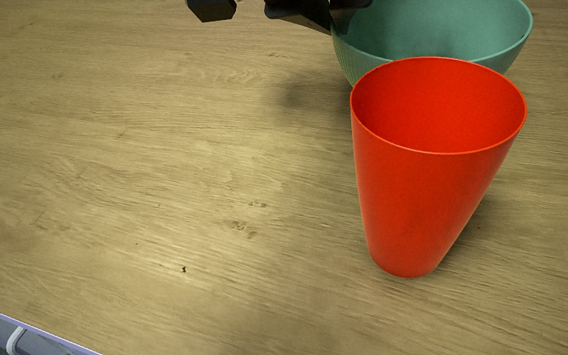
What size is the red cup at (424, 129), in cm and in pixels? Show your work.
Real size ≈ 11.8 cm
Opposite edges: (365, 237), (464, 59)
Size in pixels = √((464 - 365)² + (237 - 59)²) = 204 px
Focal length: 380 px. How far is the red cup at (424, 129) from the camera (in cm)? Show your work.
Distance from the camera = focal length · real size / size in pixels = 380 · 11.8 / 204 = 22.0 cm
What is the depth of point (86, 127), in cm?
43.1
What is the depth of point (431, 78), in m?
0.22
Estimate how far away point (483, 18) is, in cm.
32.3
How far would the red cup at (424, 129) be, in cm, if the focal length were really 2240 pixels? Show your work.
Distance from the camera = focal length · real size / size in pixels = 2240 · 11.8 / 204 = 129.6 cm
